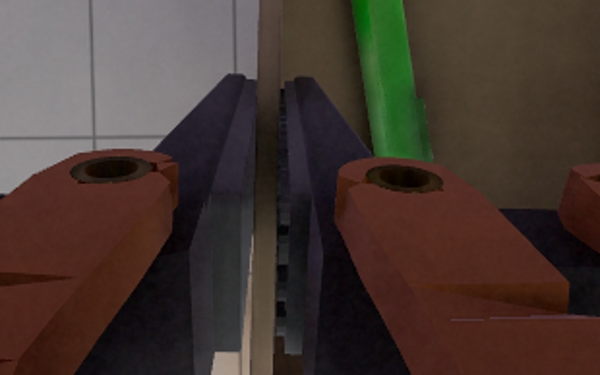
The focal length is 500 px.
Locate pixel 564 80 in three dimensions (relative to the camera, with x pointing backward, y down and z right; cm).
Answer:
(-22.8, -4.8, 11.7)

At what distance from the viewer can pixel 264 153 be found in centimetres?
8.5

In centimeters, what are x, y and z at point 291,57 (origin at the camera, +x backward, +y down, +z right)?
(-22.1, -5.7, -0.4)

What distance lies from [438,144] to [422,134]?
20 millimetres

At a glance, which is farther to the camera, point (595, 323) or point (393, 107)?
point (393, 107)

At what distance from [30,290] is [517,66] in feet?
0.782

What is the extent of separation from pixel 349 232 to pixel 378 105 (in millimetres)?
176

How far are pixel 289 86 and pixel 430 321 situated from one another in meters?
0.083

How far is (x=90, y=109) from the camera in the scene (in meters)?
1.206

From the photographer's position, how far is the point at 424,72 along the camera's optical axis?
0.225m

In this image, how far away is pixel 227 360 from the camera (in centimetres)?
122.4

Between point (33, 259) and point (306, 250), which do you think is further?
point (306, 250)

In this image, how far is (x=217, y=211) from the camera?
5.0cm

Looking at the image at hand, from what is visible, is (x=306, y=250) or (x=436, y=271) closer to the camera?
(x=436, y=271)

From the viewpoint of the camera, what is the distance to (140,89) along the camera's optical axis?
1.212 m

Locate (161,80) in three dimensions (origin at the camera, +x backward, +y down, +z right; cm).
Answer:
(-121.5, -25.9, -33.6)

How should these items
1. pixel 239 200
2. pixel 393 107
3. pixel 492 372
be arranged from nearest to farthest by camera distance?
1. pixel 492 372
2. pixel 239 200
3. pixel 393 107

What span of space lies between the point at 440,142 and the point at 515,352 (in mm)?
213

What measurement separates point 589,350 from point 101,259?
0.023 m

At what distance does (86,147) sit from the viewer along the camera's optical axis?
3.953ft

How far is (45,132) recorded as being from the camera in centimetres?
119.9

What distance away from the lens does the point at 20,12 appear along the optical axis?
3.925 feet

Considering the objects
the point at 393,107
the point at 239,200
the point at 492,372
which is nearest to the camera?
the point at 492,372
